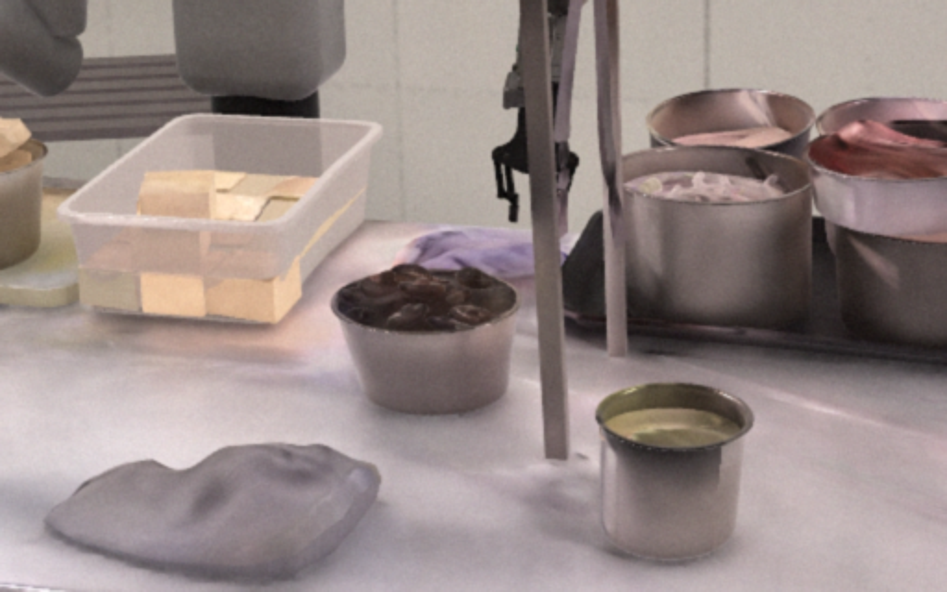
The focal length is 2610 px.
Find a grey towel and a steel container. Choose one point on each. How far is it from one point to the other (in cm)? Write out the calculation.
Grey towel: pixel (159, 522), depth: about 212.9 cm
Steel container: pixel (646, 518), depth: about 206.8 cm
Offset across the image: about 39.4 cm
Depth offset = 212.9 - 206.8 = 6.1 cm
Total distance = sqrt(offset across the image^2 + depth offset^2) = sqrt(39.4^2 + 6.1^2) = 39.9 cm
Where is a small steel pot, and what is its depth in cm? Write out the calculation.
Position in the image: (409, 363)
Edges: (348, 347), (514, 349)
Size in the image = sqrt((514 - 348)^2 + (349 - 347)^2) = 166 px
Actual size: about 15.2 cm
Depth = focal length * actual size / size in the image = 2610 * 15.2 / 166 = 239.0 cm
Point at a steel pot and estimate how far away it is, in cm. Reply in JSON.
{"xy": [868, 187], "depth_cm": 239.6}
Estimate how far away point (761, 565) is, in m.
2.077
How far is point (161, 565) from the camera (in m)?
2.096
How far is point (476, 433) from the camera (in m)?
2.336
